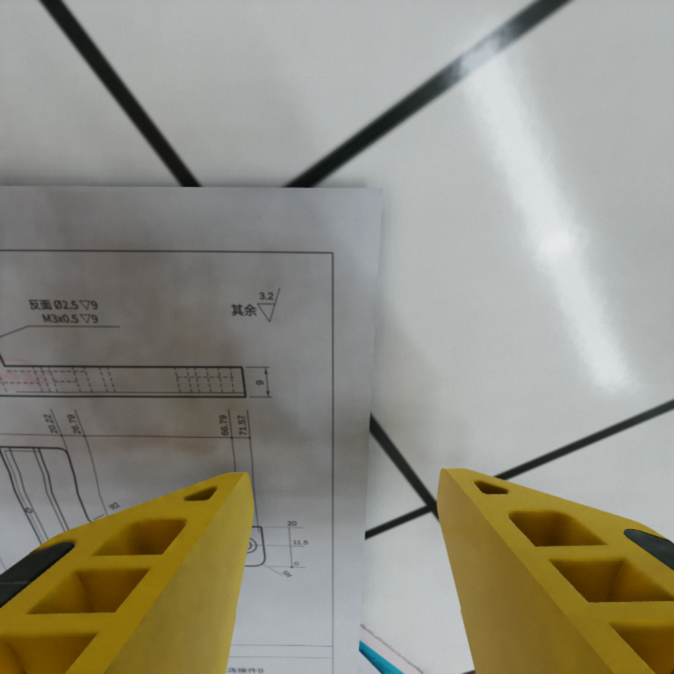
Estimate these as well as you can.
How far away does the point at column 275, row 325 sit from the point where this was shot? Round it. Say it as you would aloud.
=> nine centimetres
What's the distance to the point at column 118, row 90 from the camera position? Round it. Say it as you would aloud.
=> seven centimetres
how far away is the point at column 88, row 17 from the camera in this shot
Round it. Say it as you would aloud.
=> six centimetres
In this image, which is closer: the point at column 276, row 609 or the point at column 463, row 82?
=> the point at column 463, row 82
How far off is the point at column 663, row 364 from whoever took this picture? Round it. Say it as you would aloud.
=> nine centimetres
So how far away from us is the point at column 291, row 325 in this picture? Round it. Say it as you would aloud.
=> eight centimetres
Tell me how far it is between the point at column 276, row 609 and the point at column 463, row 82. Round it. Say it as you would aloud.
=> sixteen centimetres
